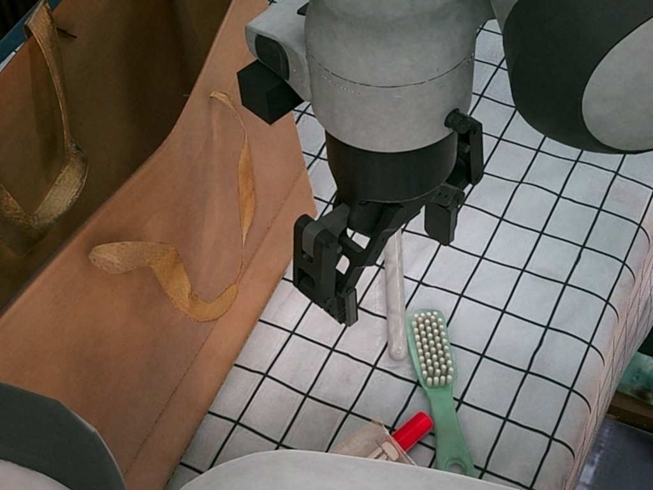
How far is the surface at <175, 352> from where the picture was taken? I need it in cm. 73.5 cm.
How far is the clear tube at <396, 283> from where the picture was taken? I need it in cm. 87.2 cm.
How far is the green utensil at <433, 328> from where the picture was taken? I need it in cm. 84.5 cm.
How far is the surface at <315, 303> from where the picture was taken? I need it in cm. 61.3 cm.
